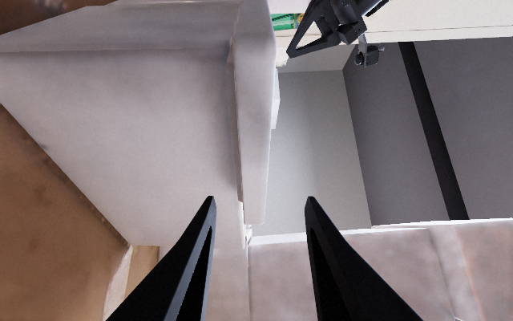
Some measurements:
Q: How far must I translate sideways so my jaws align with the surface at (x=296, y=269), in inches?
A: 2.6in to the right
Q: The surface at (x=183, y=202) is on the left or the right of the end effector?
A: left
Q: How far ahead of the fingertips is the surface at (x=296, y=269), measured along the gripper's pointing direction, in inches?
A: 2.2in
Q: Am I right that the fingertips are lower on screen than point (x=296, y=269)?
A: no
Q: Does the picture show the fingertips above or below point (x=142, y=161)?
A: below
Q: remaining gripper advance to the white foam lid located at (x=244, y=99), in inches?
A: 0.8in
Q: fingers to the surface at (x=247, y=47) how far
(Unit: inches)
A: 3.0in
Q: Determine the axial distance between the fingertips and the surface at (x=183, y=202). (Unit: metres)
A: 0.052m
